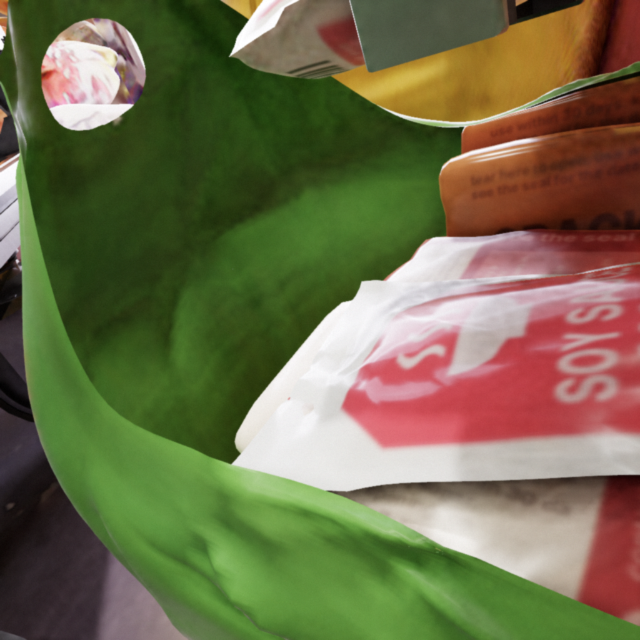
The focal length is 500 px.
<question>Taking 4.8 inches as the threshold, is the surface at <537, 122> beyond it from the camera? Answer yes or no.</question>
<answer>Yes</answer>
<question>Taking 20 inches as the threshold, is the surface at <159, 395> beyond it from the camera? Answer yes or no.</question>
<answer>No</answer>
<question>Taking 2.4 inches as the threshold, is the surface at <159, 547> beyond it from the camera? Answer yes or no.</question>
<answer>Yes</answer>
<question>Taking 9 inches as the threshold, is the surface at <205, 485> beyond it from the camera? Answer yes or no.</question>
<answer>No</answer>
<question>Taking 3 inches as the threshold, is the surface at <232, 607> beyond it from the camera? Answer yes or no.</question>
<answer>Yes</answer>
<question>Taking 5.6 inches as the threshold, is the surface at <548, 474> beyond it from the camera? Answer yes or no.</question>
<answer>No</answer>
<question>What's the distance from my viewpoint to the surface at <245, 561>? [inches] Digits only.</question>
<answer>3.4</answer>
